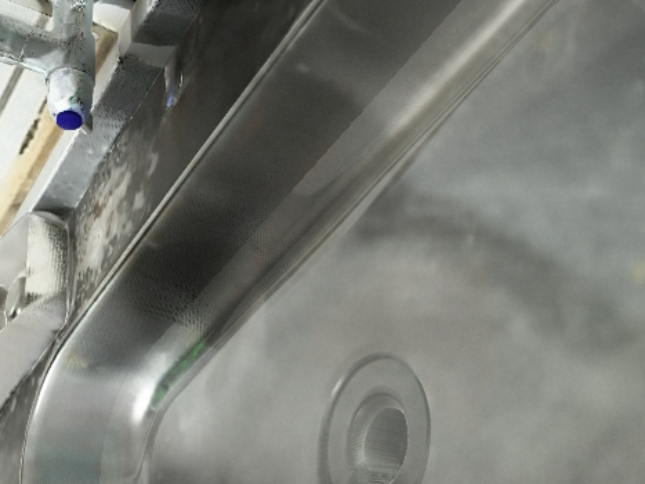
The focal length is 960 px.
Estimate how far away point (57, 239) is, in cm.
71.5
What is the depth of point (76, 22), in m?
0.560
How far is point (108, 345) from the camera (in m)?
0.684
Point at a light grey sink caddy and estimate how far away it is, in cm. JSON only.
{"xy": [20, 343], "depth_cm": 69.8}
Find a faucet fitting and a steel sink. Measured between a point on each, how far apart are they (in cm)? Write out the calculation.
Faucet fitting: at (62, 94), depth ~ 53.2 cm
Steel sink: at (210, 201), depth ~ 57.3 cm
Offset across the image ~ 9.5 cm
Depth offset = 57.3 - 53.2 = 4.1 cm
Distance = sqrt(offset across the image**2 + depth offset**2) = sqrt(9.5**2 + 4.1**2) = 10.3 cm
